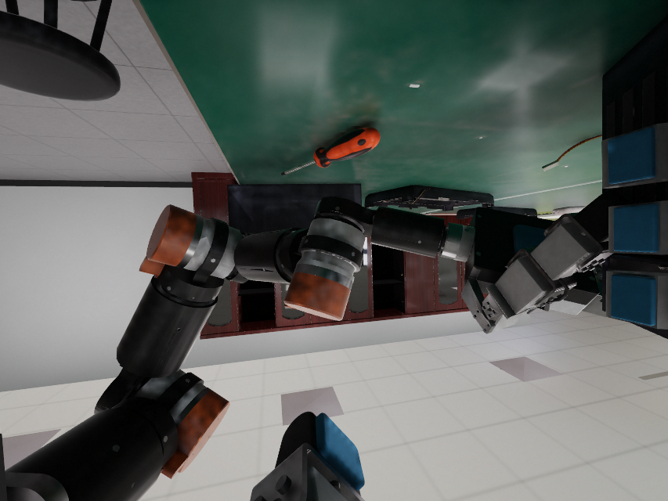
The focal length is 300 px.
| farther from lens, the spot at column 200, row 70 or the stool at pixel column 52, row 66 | The stool at pixel column 52, row 66. |
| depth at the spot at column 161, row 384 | 52.9 cm. |
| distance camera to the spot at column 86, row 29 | 128.4 cm. |
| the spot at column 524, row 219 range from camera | 33.8 cm. |
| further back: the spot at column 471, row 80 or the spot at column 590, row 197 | The spot at column 590, row 197. |
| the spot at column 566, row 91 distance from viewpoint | 24.5 cm. |
